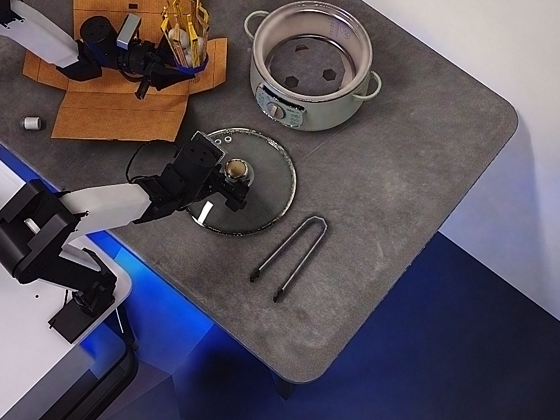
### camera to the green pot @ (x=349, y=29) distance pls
The green pot @ (x=349, y=29) is at a depth of 148 centimetres.

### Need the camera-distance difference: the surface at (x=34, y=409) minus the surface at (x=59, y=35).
The depth gap between the surface at (x=59, y=35) and the farther surface at (x=34, y=409) is 38 centimetres.

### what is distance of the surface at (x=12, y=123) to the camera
The distance between the camera and the surface at (x=12, y=123) comes out to 151 centimetres.

